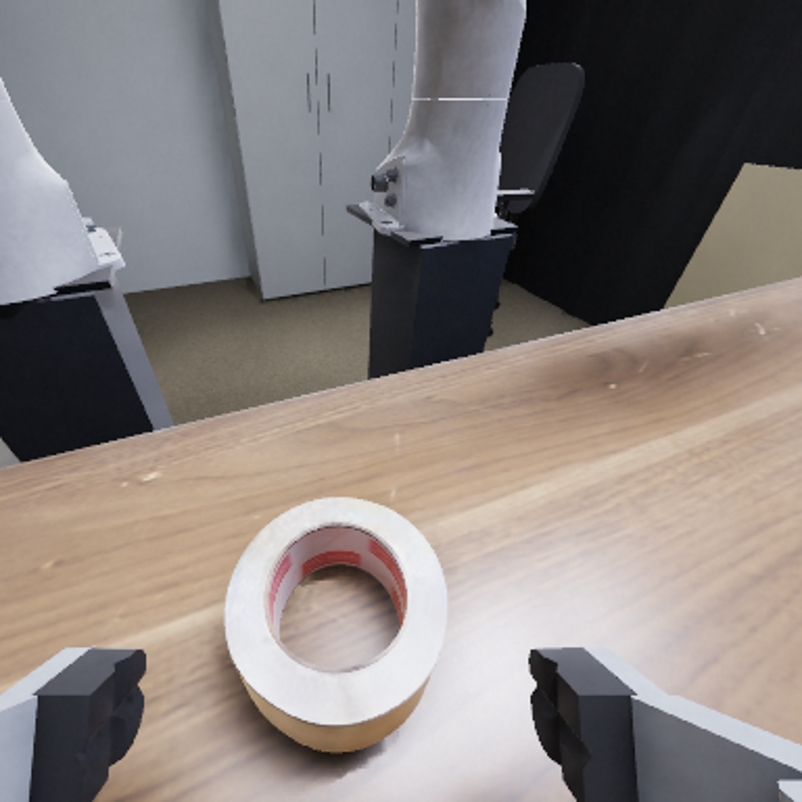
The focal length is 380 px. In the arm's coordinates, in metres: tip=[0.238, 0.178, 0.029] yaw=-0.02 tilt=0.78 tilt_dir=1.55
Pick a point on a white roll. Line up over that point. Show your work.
White roll: at (399, 554)
Where the gripper would land: (339, 708)
Gap right in the picture ≈ 0.019 m
Gap up in the picture ≈ 0.039 m
Picture right, in the arm's axes = (cos(yaw), sin(yaw)) = (cos(-0.02), sin(-0.02)) = (1.000, -0.020)
Picture up, in the arm's axes = (-sin(yaw), cos(yaw)) = (0.020, 1.000)
Move = gap right × picture right + gap up × picture up = 0.019 × (1.000, -0.020) + 0.039 × (0.020, 1.000) = (0.020, 0.039) m
New position = tip + move = (0.238, 0.178) + (0.020, 0.039) = (0.258, 0.217) m
Length of the move = √(0.020² + 0.039²) = 0.044 m
Lined up before moving (within 0.02 m)? 0.044 ≥ 0.02, so no
